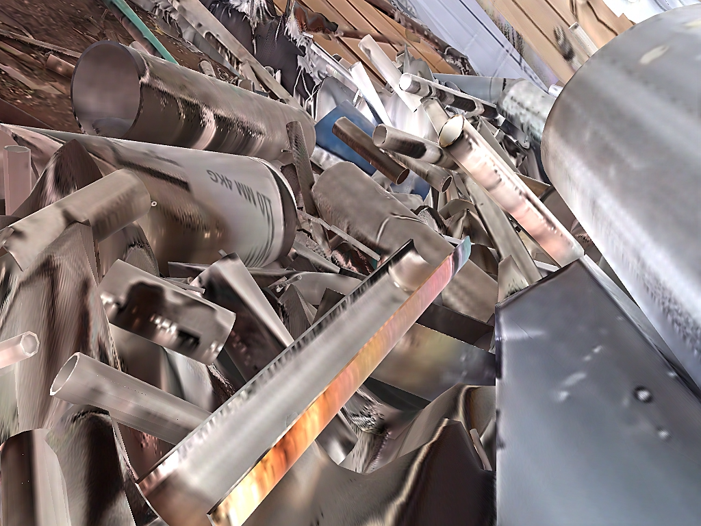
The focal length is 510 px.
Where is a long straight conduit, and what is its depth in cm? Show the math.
Location: (493, 177)
Edges: (497, 204), (522, 181)
Span in the image = sqrt((522 - 497)**2 + (204 - 181)**2) = 34 px
Actual span ~ 2.3 cm
Distance from the camera = focal length * actual span / span in the image = 510 * 2.3 / 34 = 34.5 cm
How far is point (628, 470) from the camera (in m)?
0.227
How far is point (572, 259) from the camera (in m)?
0.388
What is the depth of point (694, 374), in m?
0.258
